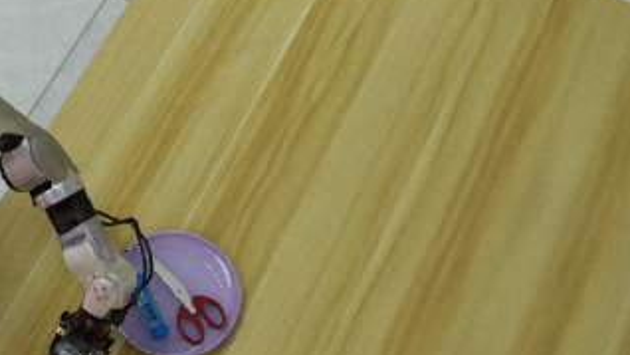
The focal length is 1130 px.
- What's the range from the camera to the red-handled scissors at column 197, row 300?
- 164 cm
- Let me know the depth of the purple plate at column 187, row 254.
- 169 cm
- Camera distance of point column 292, row 40?
- 188 cm
